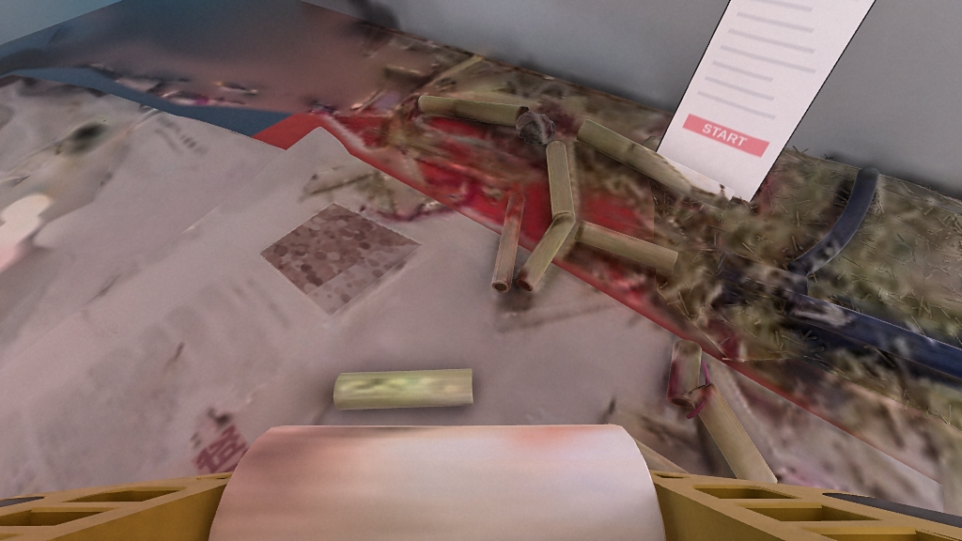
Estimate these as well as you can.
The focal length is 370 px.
Operator: Would you say the green reed tube @ (409, 394) is left or right of the gripper?
Robot: left
Operator: Determine whether the reed tubes @ (689, 365) is positioned to the right of the gripper in the frame. Answer yes or no.
Robot: Yes
Operator: tcp to the reed tubes @ (689, 365) along the approach axis, how far
[centimetres] Leave out the unit.
Robot: 11.1
